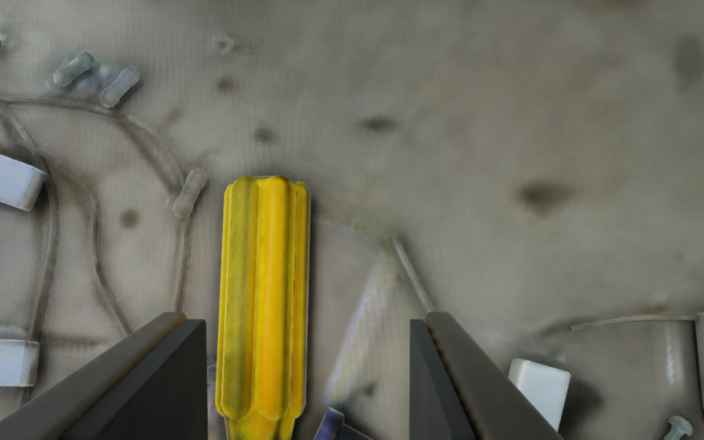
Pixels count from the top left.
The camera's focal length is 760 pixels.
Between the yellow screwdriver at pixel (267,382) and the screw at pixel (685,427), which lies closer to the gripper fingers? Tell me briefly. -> the yellow screwdriver
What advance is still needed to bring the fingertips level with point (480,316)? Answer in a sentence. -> That'd be 4.4 cm.
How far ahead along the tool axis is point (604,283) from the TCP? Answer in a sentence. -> That'd be 4.3 cm.
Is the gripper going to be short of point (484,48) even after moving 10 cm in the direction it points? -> no
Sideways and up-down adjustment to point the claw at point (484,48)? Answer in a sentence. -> You'd go 3.7 cm to the right and 6.4 cm up.
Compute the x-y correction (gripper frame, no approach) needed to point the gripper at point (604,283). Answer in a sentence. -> The in-plane displacement from the gripper axis to point (604,283) amounts to 6.1 cm to the right and 1.2 cm up.
